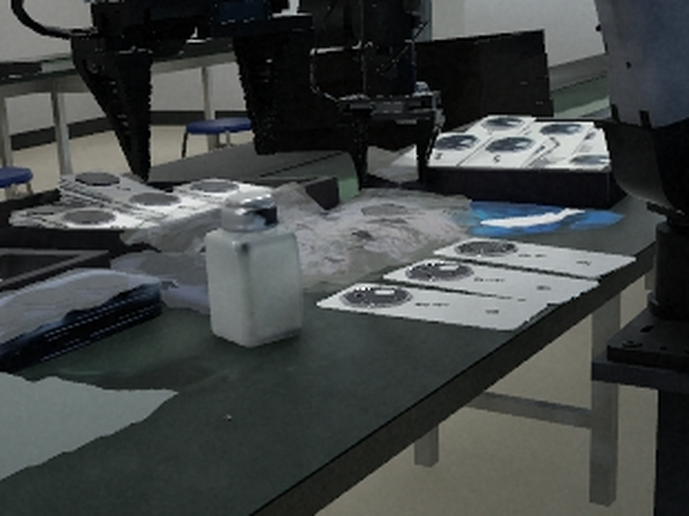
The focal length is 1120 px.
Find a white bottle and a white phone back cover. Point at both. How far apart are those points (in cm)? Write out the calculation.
White bottle: at (238, 271), depth ≈ 79.4 cm
White phone back cover: at (444, 271), depth ≈ 96.7 cm
Gap across the image ≈ 17.9 cm
Depth gap = 96.7 - 79.4 = 17.3 cm
Total distance = √(gap across the image² + depth gap²) = √(17.9² + 17.3²) = 24.9 cm
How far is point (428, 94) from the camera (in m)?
1.21
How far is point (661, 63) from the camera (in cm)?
68.1
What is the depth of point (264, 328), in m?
0.81
